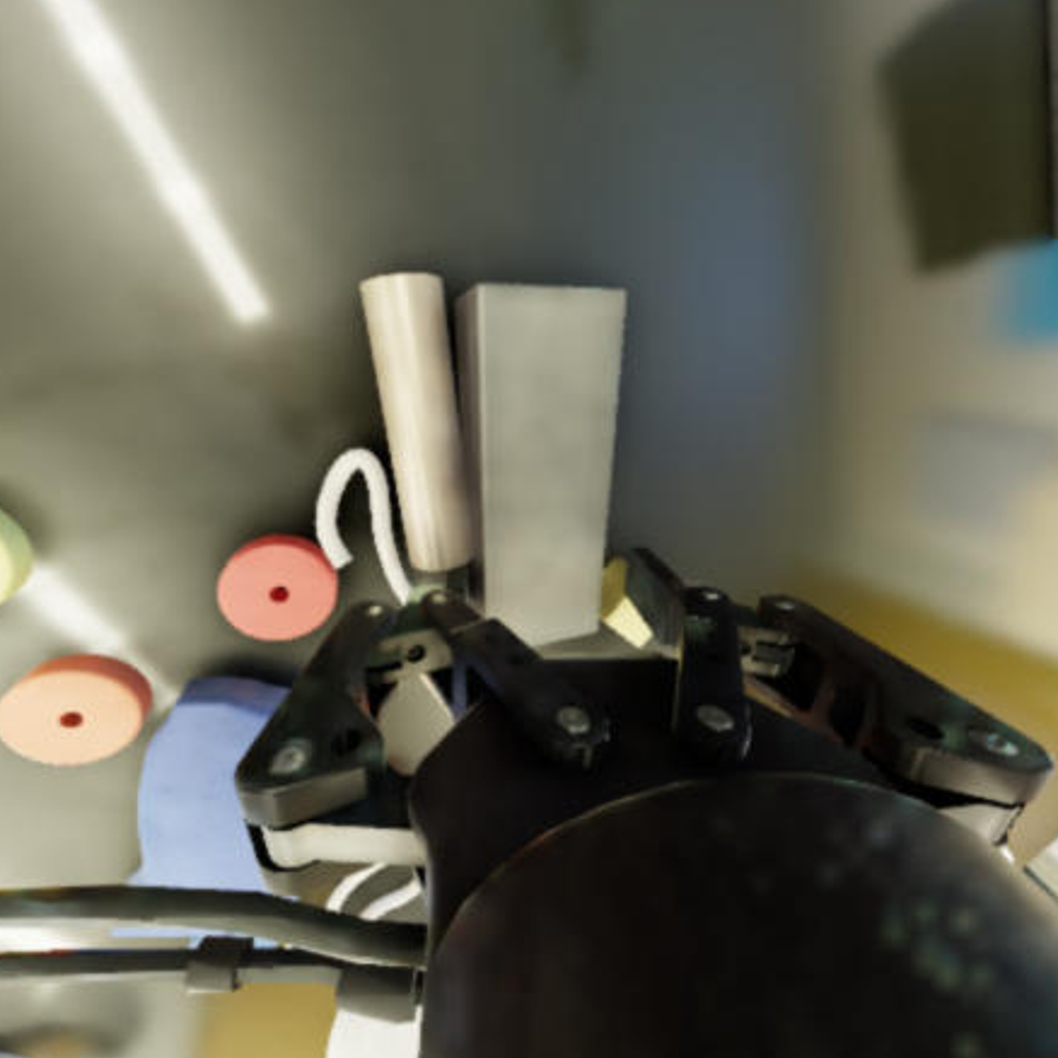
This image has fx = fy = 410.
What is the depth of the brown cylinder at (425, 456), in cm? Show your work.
Real size: about 8.9 cm
Endpoints: (399, 273), (441, 569)
Size in pixels = sqrt((441 - 399)^2 + (569 - 273)^2) = 299 px
Depth = focal length * real size / size in pixels = 410 * 8.9 / 299 = 12.2 cm
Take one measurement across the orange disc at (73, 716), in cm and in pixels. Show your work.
Real size: about 3.8 cm
Endpoints: (73, 654), (73, 763)
Size in pixels = 763 - 654 = 109 px
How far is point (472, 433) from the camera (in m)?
0.136
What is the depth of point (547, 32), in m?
0.122
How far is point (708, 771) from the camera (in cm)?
7.1
